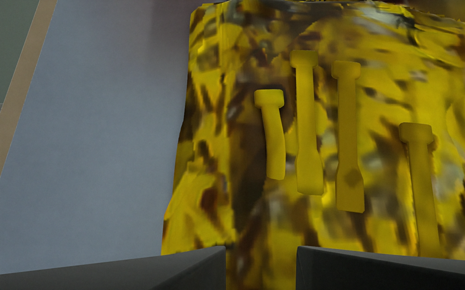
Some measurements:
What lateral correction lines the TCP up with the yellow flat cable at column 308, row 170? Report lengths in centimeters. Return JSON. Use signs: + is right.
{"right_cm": 1.8}

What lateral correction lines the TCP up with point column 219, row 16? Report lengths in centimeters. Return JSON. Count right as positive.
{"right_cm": -1.3}

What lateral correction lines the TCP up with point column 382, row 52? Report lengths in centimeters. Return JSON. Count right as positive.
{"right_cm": 5.8}

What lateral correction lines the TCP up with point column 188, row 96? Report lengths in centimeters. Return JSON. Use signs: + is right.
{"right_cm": -2.6}

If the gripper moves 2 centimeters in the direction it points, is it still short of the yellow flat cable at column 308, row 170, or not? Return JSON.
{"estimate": true}

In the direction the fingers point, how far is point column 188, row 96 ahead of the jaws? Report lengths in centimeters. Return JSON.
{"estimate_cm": 7.3}

